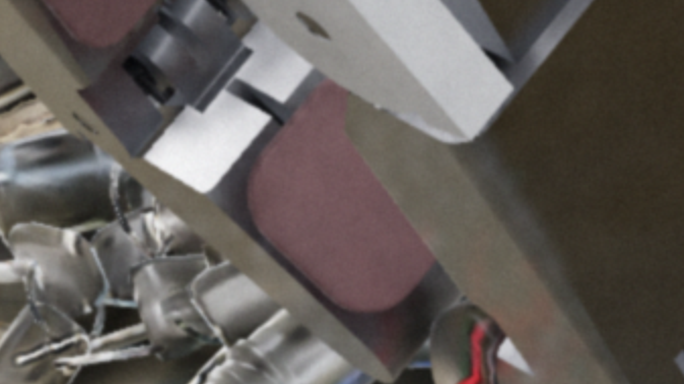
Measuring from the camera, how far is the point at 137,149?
19.18 inches

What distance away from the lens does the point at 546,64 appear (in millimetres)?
364

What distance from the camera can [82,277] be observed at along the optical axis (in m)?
0.726

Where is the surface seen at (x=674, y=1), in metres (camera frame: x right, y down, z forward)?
(0.038, -0.022, 0.376)

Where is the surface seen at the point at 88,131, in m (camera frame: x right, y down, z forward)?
(-0.038, -0.009, 0.492)

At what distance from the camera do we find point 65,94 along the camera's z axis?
0.481m

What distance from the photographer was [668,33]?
0.378 m

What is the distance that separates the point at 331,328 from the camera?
49.8cm

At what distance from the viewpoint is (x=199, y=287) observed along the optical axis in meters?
0.678

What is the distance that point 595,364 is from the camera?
399 millimetres

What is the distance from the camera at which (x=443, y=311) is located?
496mm

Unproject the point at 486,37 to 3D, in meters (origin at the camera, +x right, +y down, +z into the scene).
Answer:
(0.016, -0.017, 0.365)

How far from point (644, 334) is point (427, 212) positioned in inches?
1.19

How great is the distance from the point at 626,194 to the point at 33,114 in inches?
17.28
